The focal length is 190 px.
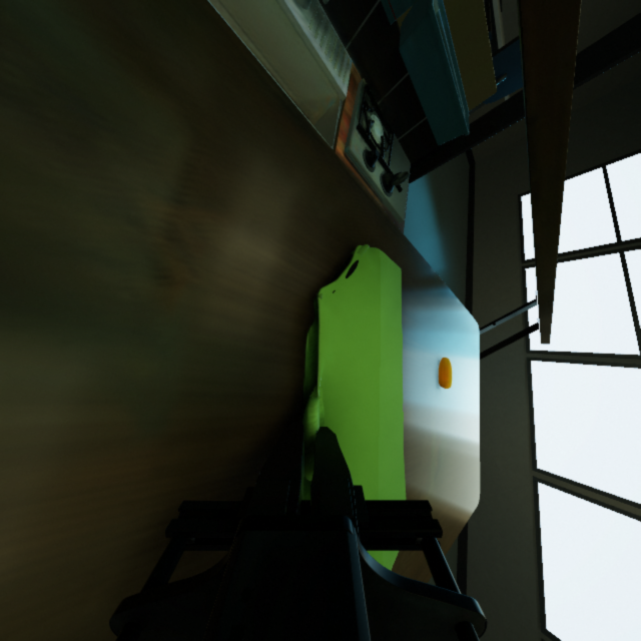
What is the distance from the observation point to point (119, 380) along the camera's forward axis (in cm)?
7.7

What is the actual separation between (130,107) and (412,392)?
316mm

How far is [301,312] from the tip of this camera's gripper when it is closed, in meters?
0.08

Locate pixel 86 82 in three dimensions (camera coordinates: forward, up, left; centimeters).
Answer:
(7.5, 9.2, 9.0)

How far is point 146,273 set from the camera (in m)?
0.08

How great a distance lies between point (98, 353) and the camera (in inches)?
2.89

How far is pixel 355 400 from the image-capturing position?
147 millimetres

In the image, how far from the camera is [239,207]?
0.366 ft

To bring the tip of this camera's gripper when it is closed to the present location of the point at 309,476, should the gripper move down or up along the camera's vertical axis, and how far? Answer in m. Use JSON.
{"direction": "down", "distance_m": 0.018}

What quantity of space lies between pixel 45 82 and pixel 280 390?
0.16m

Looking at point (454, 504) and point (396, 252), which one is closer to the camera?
point (396, 252)

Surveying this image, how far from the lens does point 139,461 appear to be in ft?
0.26

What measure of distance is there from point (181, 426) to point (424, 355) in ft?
0.94

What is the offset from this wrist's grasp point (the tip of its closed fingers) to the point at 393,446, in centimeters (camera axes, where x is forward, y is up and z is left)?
(7.8, -5.6, -7.9)

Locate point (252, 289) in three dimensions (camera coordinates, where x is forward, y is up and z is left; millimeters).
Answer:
(115, 18, 40)

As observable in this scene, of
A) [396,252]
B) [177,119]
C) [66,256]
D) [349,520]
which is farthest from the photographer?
[396,252]

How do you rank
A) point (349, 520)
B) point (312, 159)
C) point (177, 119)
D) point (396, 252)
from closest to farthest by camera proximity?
point (349, 520), point (177, 119), point (312, 159), point (396, 252)

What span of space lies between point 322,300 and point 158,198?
95 mm

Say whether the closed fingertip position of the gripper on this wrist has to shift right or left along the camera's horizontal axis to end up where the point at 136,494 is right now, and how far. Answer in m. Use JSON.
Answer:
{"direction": "left", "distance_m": 0.068}

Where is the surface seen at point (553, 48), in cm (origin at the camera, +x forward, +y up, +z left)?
(7.3, 10.3, -8.8)

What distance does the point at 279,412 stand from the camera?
0.12 metres

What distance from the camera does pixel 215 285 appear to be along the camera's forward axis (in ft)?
0.33

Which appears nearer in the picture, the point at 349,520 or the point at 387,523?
the point at 349,520

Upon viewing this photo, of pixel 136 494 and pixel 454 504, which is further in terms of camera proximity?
pixel 454 504

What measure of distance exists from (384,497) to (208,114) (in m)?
0.30

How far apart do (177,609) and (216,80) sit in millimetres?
216

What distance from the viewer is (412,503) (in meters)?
0.08
